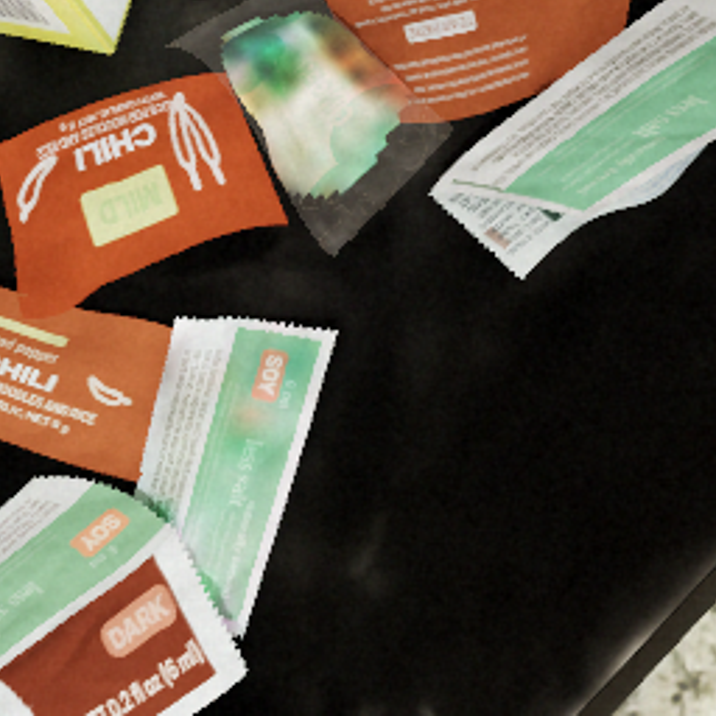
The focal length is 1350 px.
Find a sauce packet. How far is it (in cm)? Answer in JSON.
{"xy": [258, 401], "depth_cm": 34.9}
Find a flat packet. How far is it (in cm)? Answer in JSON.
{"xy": [667, 79], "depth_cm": 33.2}
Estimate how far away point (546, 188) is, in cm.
33.7
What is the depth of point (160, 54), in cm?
38.3
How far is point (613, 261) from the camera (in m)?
0.34
